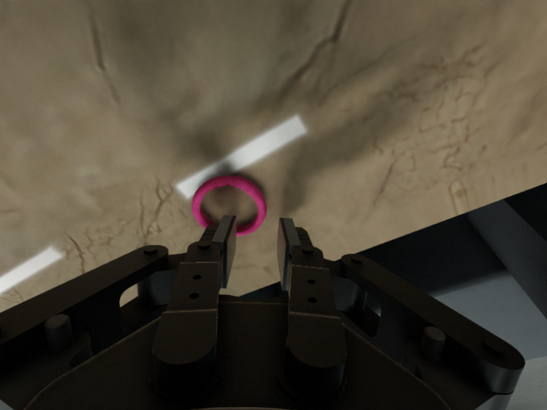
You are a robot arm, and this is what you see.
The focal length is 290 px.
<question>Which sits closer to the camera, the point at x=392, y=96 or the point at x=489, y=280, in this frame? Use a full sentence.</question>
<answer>Of the point at x=489, y=280 and the point at x=392, y=96, the one nearer the lens is the point at x=392, y=96.</answer>
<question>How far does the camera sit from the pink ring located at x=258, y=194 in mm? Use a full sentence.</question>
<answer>In this image, the depth of the pink ring located at x=258, y=194 is roughly 155 mm.</answer>
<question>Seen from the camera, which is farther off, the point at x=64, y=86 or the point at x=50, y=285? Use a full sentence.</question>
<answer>Of the point at x=64, y=86 and the point at x=50, y=285, the one sitting further away is the point at x=50, y=285.</answer>
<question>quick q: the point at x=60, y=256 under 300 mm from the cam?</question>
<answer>Yep.</answer>
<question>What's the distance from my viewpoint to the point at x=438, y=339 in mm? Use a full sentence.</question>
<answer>The camera sees the point at x=438, y=339 at a depth of 75 mm.</answer>
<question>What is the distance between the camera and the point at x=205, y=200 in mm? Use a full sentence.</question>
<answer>The point at x=205, y=200 lies at roughly 166 mm from the camera.</answer>
